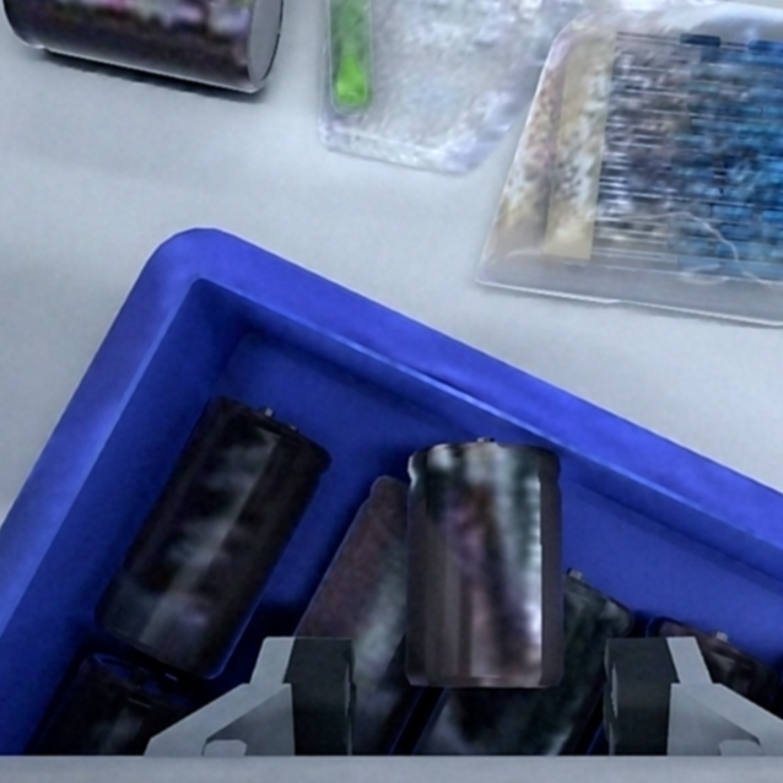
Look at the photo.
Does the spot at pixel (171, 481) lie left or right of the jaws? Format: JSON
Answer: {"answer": "left"}
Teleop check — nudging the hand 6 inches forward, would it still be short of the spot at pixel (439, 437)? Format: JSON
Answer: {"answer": false}
